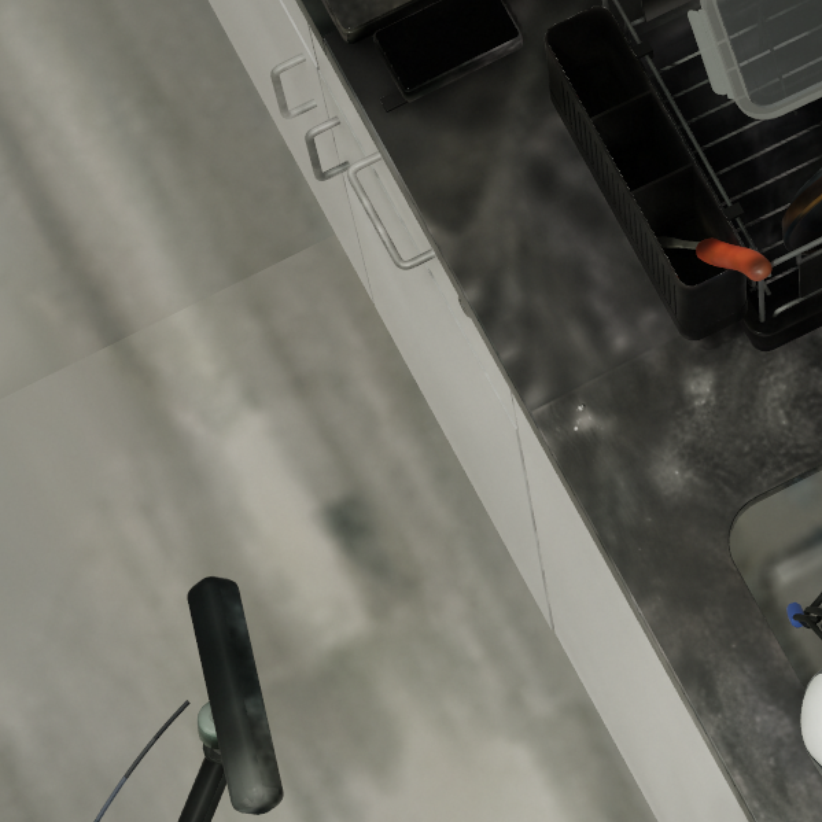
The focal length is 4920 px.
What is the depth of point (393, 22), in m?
4.092
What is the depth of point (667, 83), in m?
4.068
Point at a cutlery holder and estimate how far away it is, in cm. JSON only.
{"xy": [593, 70], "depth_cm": 402.5}
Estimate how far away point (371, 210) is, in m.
4.173
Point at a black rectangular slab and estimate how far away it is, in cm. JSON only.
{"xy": [502, 48], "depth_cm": 406.9}
